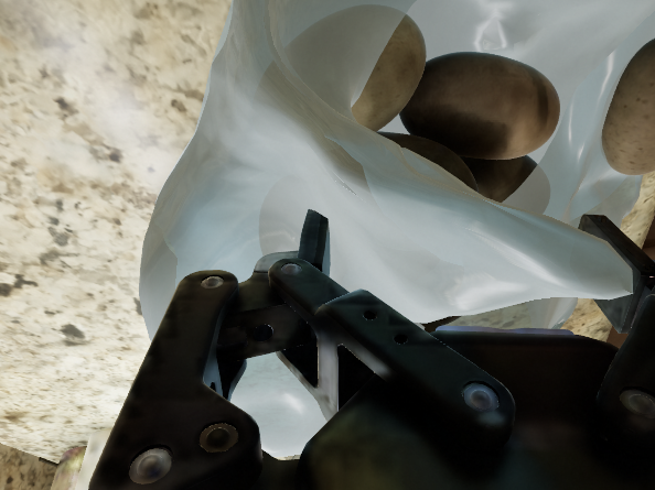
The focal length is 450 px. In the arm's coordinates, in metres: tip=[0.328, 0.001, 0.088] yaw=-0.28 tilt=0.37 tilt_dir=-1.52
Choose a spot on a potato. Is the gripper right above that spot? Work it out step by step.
Potato: pixel (644, 121)
Where the gripper would land: (439, 202)
Error right in the image ≈ 0.101 m
Error up in the image ≈ 0.008 m
Image right, in the arm's axes = (cos(yaw), sin(yaw)) = (cos(-0.28), sin(-0.28)) = (0.961, -0.276)
Image up, in the arm's axes = (-sin(yaw), cos(yaw)) = (0.276, 0.961)
Move = error right · image right + error up · image up = 0.101 · (0.961, -0.276) + 0.008 · (0.276, 0.961) = (0.099, -0.020) m
Target = tip + move = (0.328, 0.001) + (0.099, -0.020) = (0.427, -0.019) m
Distance to move = √(0.099² + (-0.020)²) = 0.101 m
Lined up (within 0.02 m)? 0.101 ≥ 0.02, so no
